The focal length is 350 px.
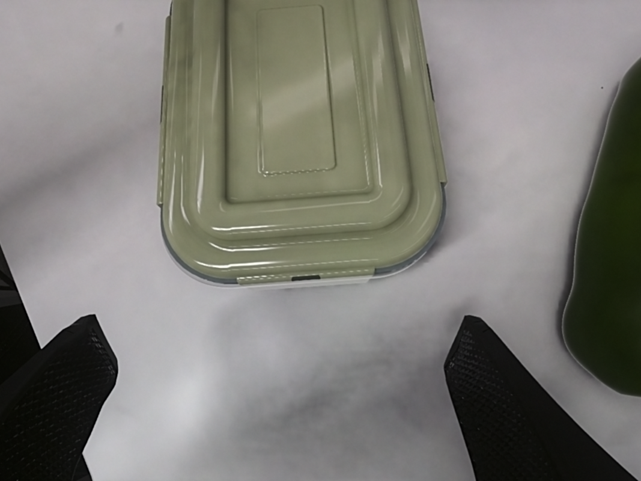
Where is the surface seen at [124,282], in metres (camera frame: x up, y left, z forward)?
(-0.021, 0.097, 0.174)

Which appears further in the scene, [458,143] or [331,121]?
[458,143]

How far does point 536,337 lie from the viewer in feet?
0.529

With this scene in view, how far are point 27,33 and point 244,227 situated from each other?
218 millimetres

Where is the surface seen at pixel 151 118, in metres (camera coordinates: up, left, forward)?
(0.068, 0.094, 0.196)

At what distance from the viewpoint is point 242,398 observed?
15.9cm

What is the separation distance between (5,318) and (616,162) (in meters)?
0.699

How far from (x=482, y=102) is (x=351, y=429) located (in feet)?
0.584

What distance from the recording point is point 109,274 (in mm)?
175

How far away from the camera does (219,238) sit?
118 mm

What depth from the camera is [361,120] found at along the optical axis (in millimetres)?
128

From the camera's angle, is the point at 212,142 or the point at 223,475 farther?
the point at 223,475

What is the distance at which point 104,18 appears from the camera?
0.214 metres

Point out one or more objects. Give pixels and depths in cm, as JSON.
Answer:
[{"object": "green lunch box", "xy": [211, 284], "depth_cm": 12.3}]

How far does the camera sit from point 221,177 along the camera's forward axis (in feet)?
0.398

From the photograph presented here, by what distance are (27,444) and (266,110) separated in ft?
0.375

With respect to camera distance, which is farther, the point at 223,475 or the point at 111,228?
the point at 111,228

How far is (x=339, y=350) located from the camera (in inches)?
6.41
